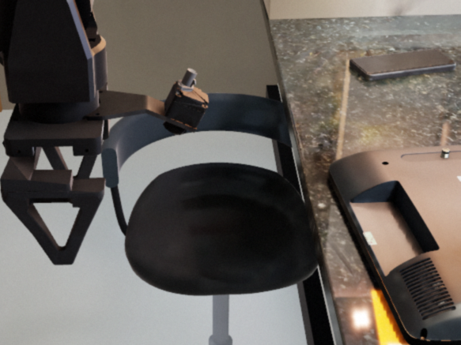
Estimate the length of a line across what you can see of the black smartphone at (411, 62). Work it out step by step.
Real size ≈ 17.2 cm
Edges: (354, 70), (449, 58)
Size in pixels = √((449 - 354)² + (70 - 58)²) = 96 px
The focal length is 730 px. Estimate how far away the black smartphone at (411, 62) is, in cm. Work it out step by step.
Depth = focal length × real size / size in pixels = 730 × 17.2 / 96 = 130.8 cm
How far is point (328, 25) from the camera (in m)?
1.485
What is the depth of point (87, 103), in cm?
50.2
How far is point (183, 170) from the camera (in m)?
1.599
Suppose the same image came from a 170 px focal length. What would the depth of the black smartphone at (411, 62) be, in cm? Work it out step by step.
Depth = focal length × real size / size in pixels = 170 × 17.2 / 96 = 30.5 cm
